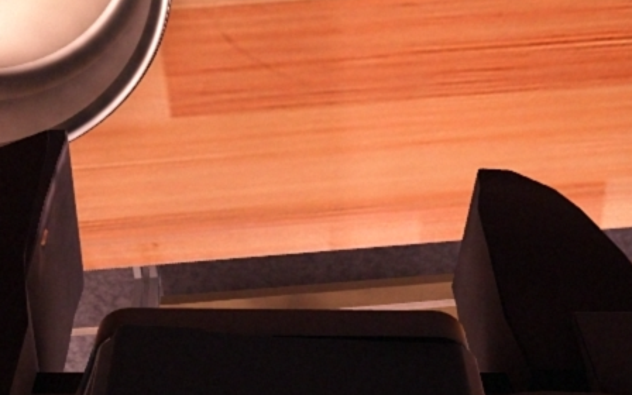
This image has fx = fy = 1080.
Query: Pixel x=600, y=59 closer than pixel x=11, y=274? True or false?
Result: false
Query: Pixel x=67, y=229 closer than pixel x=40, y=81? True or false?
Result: true
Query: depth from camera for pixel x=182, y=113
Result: ~0.277 m
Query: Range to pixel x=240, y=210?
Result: ~0.297 m
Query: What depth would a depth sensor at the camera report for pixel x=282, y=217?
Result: ~0.300 m
